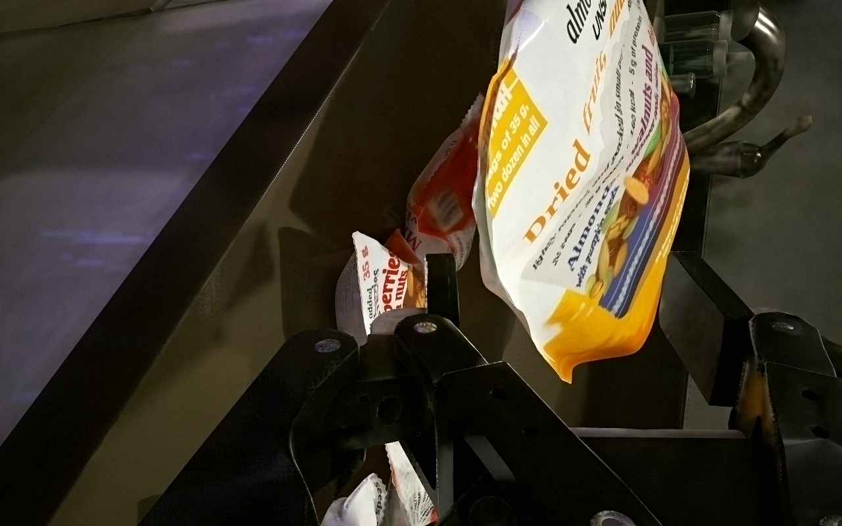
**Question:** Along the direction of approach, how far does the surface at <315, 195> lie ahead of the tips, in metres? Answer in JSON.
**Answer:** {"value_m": 0.098}

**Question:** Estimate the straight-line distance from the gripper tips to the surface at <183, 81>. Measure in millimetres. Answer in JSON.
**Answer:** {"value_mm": 265}

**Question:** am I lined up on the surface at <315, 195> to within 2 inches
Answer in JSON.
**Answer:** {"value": false}

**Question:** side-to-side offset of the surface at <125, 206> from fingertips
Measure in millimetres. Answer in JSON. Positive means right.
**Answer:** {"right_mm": -169}

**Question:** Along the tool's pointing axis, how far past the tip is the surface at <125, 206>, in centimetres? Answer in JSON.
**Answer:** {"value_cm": 11.1}

